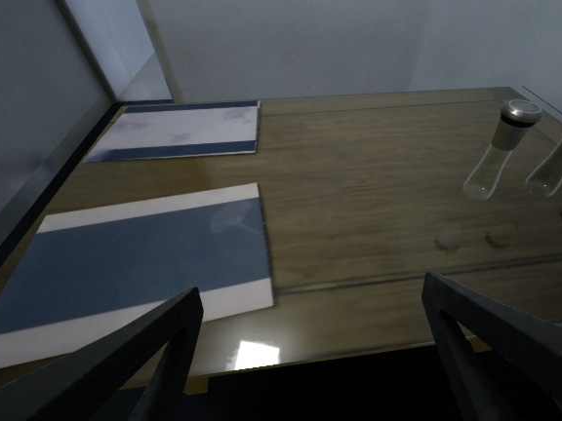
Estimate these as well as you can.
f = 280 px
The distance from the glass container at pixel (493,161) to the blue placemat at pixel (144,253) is 67 centimeters.
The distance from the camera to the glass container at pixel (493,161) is 48 centimeters.
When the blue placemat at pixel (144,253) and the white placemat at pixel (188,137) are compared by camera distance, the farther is the white placemat.
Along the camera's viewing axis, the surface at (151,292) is 48 centimeters out.
